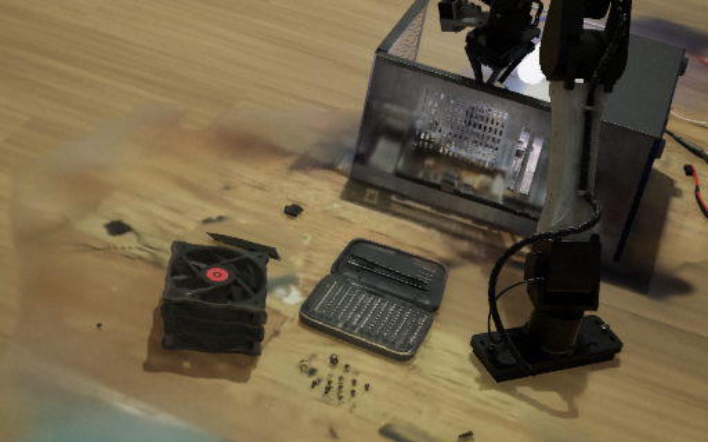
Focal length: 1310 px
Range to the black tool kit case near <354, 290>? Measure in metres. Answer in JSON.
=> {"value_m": 1.70}
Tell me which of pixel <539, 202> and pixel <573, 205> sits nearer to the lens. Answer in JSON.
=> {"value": "pixel <573, 205>"}
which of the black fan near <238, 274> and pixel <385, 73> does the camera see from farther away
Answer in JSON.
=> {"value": "pixel <385, 73>"}
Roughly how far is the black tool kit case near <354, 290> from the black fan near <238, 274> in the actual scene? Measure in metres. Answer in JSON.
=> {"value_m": 0.17}
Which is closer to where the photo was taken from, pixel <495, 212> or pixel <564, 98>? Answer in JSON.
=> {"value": "pixel <564, 98>"}
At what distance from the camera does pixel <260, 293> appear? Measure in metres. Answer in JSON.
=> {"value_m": 1.55}
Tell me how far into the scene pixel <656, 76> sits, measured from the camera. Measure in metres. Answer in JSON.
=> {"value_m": 1.94}
